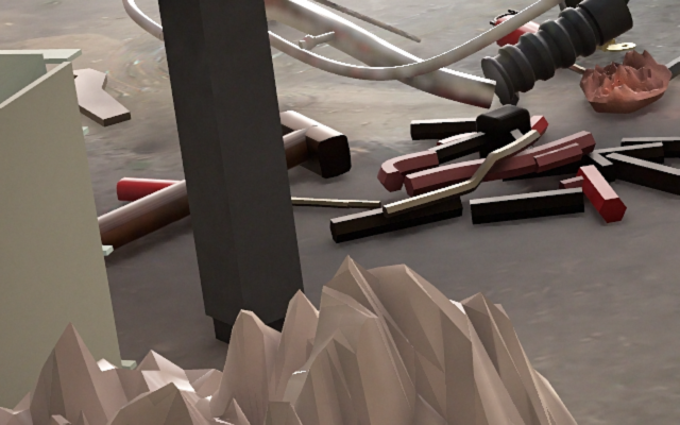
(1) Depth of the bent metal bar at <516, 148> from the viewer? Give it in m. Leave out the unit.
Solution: 1.69
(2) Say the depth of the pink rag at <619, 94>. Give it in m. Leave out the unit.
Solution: 1.82
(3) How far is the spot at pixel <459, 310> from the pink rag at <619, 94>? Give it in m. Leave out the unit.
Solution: 1.10
